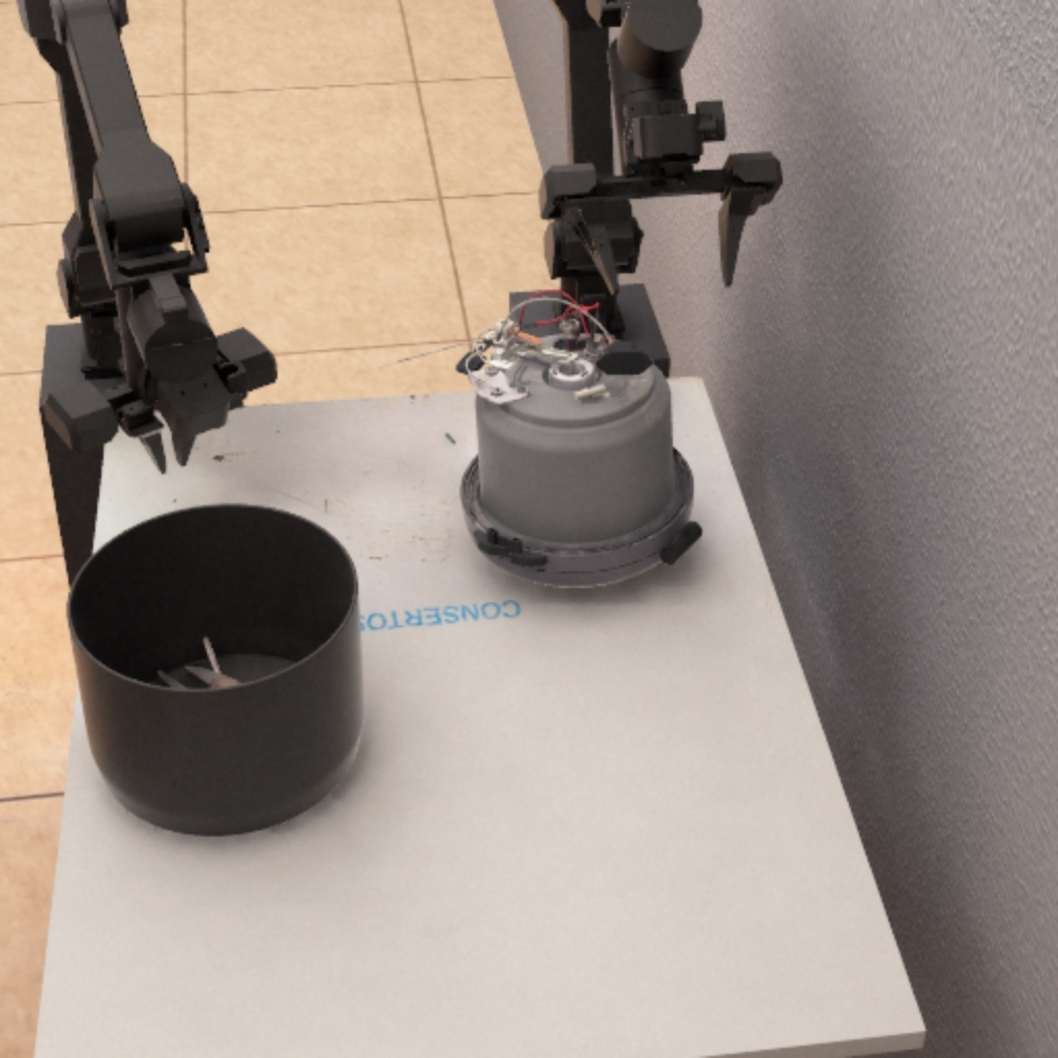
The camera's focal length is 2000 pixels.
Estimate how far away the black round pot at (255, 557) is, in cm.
149.4
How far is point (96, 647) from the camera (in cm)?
148.5
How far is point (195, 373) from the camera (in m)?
1.552
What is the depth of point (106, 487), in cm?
176.5
